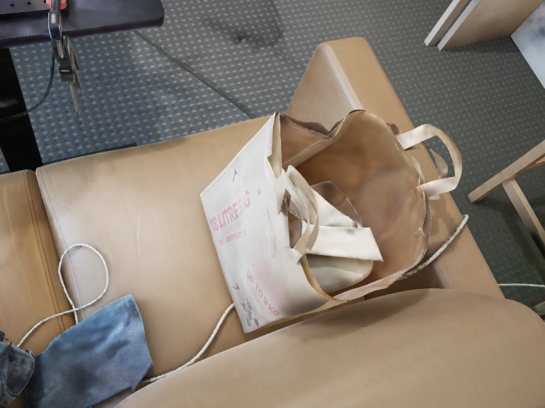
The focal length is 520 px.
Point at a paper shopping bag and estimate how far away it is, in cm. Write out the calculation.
Pixel: (356, 146)
Edge pixels: (212, 237), (461, 161)
Size in pixels = √((461 - 212)² + (237 - 161)²) = 260 px
Physical size ≈ 46.4 cm
Distance from the camera = focal length × physical size / size in pixels = 520 × 46.4 / 260 = 92.8 cm
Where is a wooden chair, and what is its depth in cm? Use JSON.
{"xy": [514, 194], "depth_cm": 170.3}
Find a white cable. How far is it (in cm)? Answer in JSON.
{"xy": [218, 324], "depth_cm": 98.9}
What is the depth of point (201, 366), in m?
0.797
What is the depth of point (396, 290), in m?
1.033
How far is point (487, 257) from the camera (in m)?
1.783
